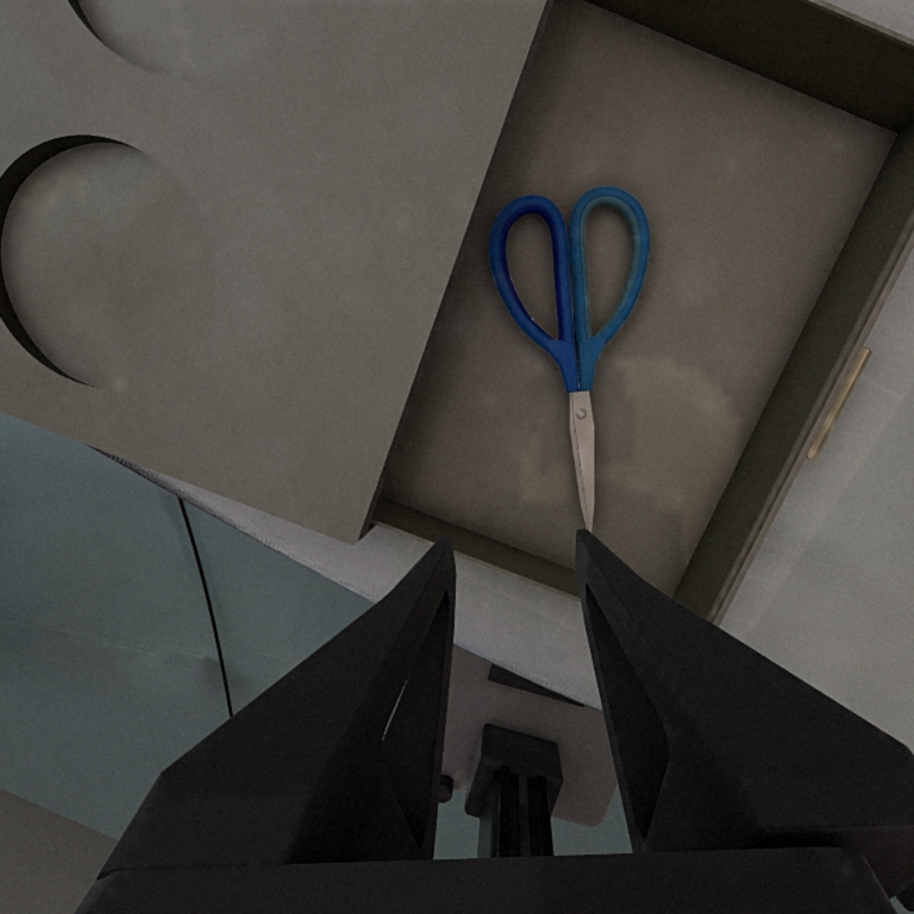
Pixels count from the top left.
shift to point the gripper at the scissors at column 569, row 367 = right 2.7 centimetres, up 2.7 centimetres
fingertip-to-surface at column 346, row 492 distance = 7.2 centimetres
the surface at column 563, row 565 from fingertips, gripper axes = right 2.7 centimetres, down 6.3 centimetres, forward 5.6 centimetres
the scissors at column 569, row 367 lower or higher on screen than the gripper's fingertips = higher
